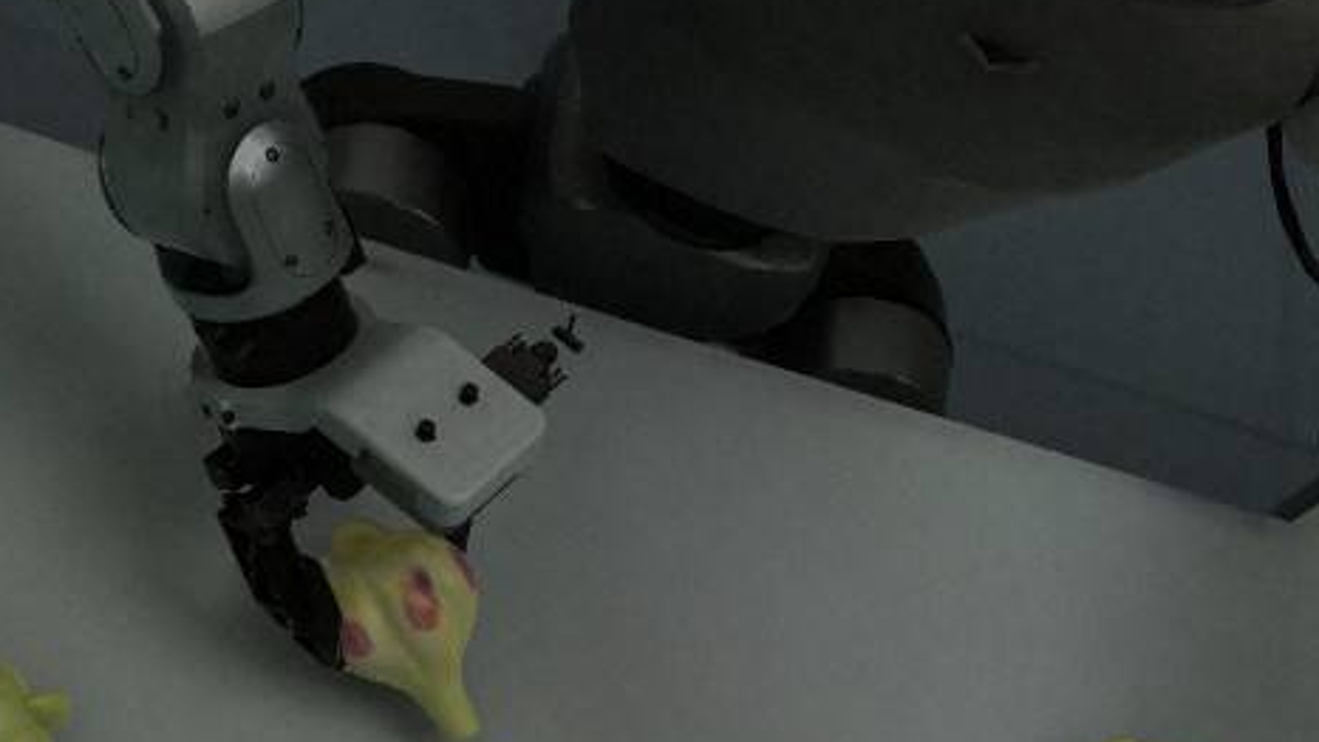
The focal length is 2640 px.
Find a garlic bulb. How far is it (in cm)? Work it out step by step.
Location: (425, 621)
Edges: (342, 630), (469, 630)
Size in the image = 469 - 342 = 127 px
Real size ~ 4.6 cm
Distance = focal length * real size / size in the image = 2640 * 4.6 / 127 = 95.6 cm
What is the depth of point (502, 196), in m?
1.130
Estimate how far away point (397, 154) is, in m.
1.095
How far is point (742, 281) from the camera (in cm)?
110.9
